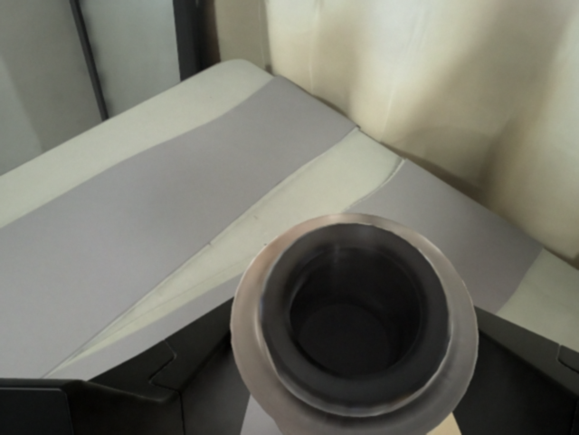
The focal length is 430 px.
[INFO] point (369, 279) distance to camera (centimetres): 8
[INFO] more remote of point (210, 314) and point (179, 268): point (179, 268)
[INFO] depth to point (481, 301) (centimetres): 43
